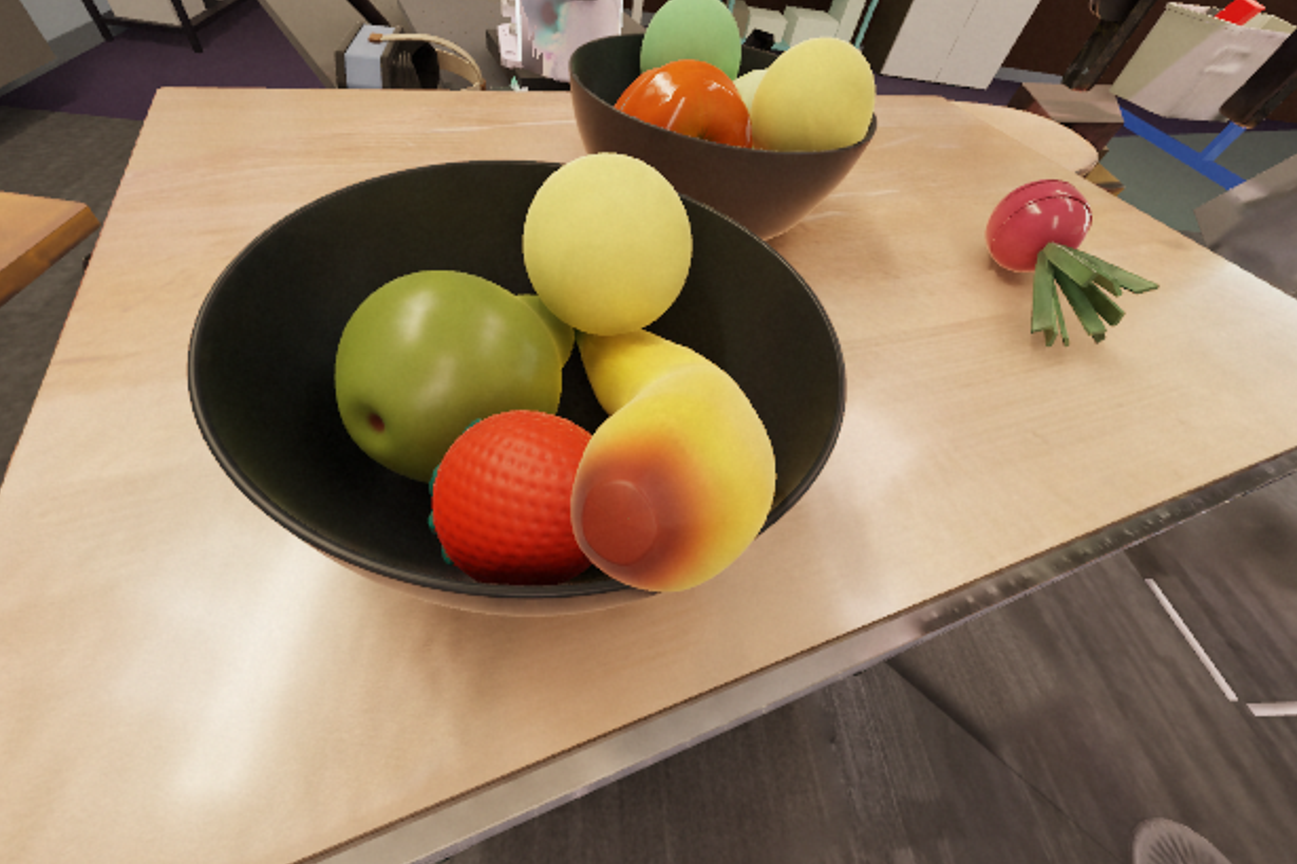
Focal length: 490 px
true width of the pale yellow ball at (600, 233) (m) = 0.06
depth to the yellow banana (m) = 0.05
